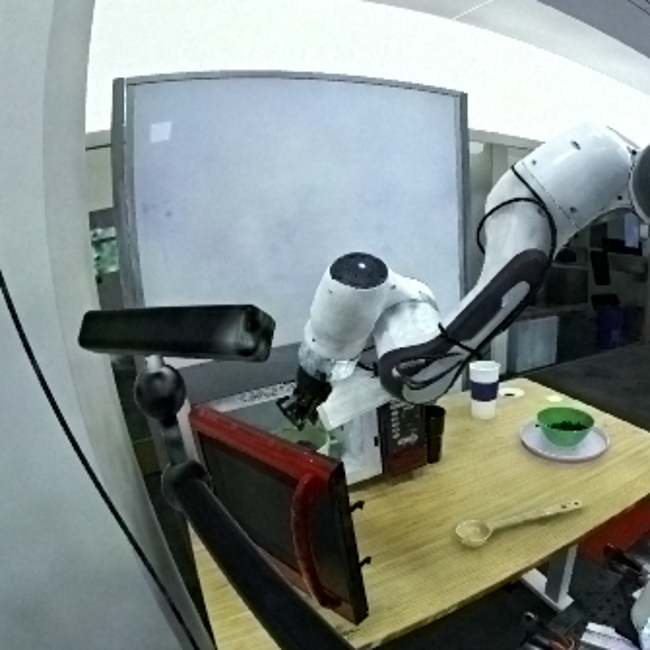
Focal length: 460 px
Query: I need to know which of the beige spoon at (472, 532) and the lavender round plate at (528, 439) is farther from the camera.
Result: It's the lavender round plate.
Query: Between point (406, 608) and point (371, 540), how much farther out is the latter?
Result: Around 0.186 m, I think.
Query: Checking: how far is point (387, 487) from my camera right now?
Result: 0.991 m or so.
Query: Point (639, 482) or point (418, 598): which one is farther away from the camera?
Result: The more distant is point (639, 482).
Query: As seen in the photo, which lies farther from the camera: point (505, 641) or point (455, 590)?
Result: It would be point (505, 641).
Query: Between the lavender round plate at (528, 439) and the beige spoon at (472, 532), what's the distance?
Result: The distance is about 0.436 m.
